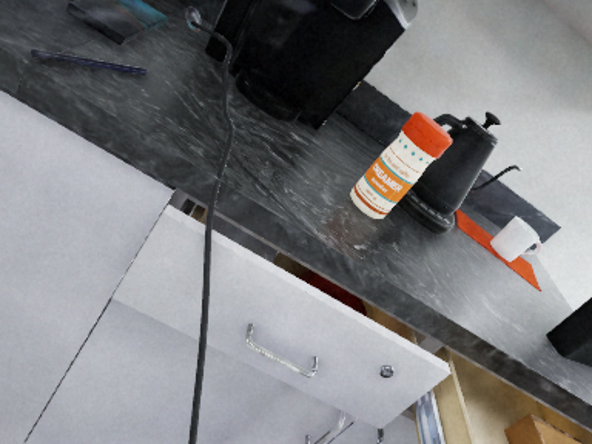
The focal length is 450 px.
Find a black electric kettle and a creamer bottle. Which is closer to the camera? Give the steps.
Black electric kettle: at (458, 176), depth ~ 85.7 cm
Creamer bottle: at (369, 199), depth ~ 71.7 cm
Depths: 71.7 < 85.7
Closer to the camera: creamer bottle
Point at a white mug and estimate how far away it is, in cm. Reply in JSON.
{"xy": [514, 241], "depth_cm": 101.5}
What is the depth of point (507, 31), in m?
1.01
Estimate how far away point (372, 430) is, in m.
0.78
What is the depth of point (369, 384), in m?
0.65
